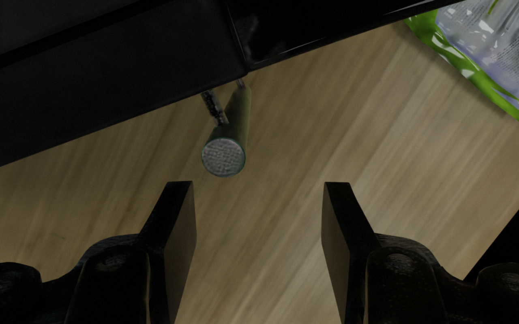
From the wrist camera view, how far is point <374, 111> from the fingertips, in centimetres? approx 27.5 centimetres
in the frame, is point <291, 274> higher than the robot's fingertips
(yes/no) No.
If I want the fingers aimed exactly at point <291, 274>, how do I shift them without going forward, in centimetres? 3.5 centimetres right and 20.4 centimetres down to line up with point <291, 274>.
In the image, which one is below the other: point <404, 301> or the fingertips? In the image, point <404, 301> is below the fingertips.
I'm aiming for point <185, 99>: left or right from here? Left!
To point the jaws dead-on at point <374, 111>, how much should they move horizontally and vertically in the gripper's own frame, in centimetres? To line the gripper up with point <374, 111> in its own frame, it should move 10.9 centimetres right and 2.8 centimetres down.
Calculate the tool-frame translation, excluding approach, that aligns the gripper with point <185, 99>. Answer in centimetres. The sideways and vertical offset from the gripper's axis to point <185, 99> is 6.8 centimetres left and 1.6 centimetres down.
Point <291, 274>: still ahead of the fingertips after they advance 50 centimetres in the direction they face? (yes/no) no
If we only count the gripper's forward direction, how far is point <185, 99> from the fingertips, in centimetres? 25.0 centimetres from the fingertips.
